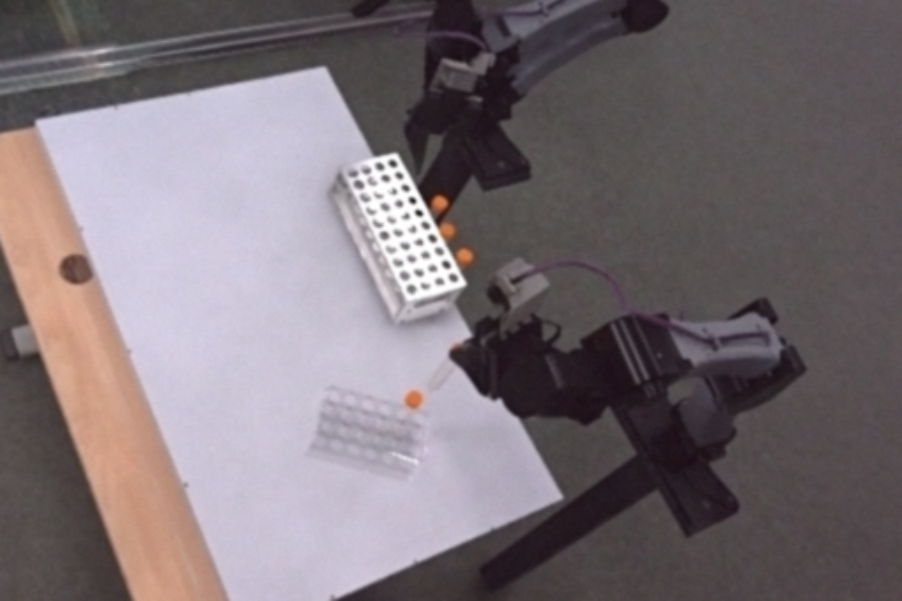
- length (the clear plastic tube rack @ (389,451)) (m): 0.16
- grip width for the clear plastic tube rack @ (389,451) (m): 0.11
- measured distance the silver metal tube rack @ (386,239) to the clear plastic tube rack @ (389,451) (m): 0.35
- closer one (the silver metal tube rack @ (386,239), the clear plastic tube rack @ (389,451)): clear plastic tube rack
